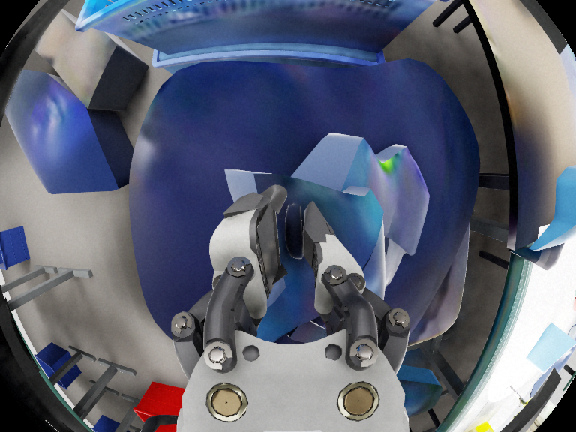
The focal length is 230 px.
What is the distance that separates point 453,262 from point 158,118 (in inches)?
23.84

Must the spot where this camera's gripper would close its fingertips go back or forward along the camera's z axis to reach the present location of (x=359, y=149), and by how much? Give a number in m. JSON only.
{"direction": "forward", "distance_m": 0.071}

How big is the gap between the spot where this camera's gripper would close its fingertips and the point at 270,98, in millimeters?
213

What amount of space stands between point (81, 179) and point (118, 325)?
1056 millimetres

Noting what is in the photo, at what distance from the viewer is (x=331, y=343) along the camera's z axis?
0.208 feet

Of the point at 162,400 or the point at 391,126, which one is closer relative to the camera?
the point at 391,126

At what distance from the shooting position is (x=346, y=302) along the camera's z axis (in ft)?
0.235

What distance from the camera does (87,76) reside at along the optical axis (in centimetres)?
52.4

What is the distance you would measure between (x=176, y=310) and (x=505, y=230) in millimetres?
917

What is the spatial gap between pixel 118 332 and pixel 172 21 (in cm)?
173.3

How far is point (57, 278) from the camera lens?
2.805ft

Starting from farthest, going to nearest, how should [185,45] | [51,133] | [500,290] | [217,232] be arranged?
[500,290]
[51,133]
[185,45]
[217,232]

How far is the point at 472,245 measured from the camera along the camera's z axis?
0.959m

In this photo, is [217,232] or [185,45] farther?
[185,45]

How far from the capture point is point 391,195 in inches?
10.04

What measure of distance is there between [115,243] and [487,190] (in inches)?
82.02

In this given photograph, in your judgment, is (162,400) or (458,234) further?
(162,400)

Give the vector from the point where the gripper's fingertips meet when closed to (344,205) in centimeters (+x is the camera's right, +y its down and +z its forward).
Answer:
(3.8, -0.6, 2.8)

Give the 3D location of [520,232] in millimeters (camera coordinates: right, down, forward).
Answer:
(384, 27, 232)

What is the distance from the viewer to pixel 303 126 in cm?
27.7

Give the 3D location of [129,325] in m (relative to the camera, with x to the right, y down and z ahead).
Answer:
(-1.025, 0.710, 1.092)

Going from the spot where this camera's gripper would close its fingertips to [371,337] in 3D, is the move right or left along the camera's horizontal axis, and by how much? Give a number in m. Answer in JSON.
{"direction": "right", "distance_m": 0.022}

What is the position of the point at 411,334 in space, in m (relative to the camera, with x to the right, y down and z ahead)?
(0.271, 0.259, 0.400)

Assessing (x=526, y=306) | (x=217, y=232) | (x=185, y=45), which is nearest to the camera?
(x=217, y=232)

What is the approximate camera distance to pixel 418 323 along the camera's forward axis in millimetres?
395

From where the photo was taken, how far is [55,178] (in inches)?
24.22

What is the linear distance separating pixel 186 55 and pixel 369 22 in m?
0.505
